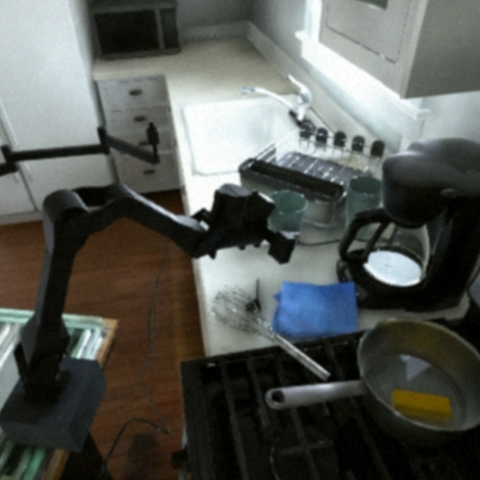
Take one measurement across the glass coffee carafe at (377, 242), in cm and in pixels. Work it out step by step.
Physical span ≈ 18.4 cm
Edge pixels: (346, 230), (427, 262)
Span in pixels = sqrt((427 - 346)^2 + (262 - 230)^2) = 87 px
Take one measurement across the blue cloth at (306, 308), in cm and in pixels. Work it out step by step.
Physical span ≈ 17.1 cm
Edge pixels: (276, 308), (356, 308)
Span in pixels = 356 - 276 = 80 px
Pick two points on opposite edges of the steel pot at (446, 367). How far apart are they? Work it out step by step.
Physical span ≈ 17.4 cm
Edge pixels: (375, 421), (402, 317)
Span in pixels = sqrt((402 - 375)^2 + (421 - 317)^2) = 107 px
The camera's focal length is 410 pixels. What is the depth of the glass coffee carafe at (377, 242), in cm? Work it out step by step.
Depth = focal length * physical span / span in pixels = 410 * 18.4 / 87 = 86.7 cm
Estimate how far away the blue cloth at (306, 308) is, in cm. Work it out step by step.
Depth = focal length * physical span / span in pixels = 410 * 17.1 / 80 = 87.6 cm
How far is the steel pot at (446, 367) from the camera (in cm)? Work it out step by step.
Depth = focal length * physical span / span in pixels = 410 * 17.4 / 107 = 66.7 cm
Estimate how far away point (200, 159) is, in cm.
142.4
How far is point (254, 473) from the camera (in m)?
0.66
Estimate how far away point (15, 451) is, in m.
0.80
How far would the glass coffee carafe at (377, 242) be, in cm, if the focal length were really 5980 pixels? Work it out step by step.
Depth = focal length * physical span / span in pixels = 5980 * 18.4 / 87 = 1264.7 cm
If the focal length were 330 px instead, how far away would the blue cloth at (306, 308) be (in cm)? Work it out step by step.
Depth = focal length * physical span / span in pixels = 330 * 17.1 / 80 = 70.5 cm
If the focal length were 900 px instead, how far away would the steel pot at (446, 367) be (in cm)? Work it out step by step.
Depth = focal length * physical span / span in pixels = 900 * 17.4 / 107 = 146.4 cm
